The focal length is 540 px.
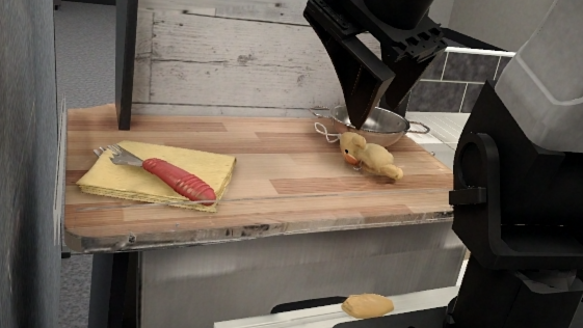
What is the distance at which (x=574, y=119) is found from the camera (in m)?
0.23

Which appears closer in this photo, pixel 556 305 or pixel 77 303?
pixel 556 305

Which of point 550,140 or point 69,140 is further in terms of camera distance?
point 69,140

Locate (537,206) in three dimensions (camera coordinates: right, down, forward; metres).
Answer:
(0.124, 0.021, 0.263)

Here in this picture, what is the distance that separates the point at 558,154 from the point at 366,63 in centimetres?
23.6

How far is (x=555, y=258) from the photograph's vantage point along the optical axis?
26.9 cm

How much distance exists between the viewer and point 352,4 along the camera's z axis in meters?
0.46

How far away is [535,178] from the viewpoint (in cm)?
24.9

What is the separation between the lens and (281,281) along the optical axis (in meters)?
0.50

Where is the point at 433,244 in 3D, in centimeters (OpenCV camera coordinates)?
(14.8, 8.4, 55.1)

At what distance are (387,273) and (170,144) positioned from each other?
0.26 metres

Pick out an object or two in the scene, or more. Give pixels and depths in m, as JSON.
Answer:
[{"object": "yellow plush duck", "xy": [350, 143], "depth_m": 0.565}, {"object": "fork", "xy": [190, 182], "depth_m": 0.453}]

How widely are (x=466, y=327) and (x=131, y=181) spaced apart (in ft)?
0.99

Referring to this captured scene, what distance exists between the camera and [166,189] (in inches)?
18.39

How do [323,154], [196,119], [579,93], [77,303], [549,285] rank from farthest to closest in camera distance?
[77,303] > [196,119] > [323,154] > [549,285] > [579,93]

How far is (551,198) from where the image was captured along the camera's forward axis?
0.26 m

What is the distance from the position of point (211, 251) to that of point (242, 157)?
0.419 feet

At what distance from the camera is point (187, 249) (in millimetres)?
455
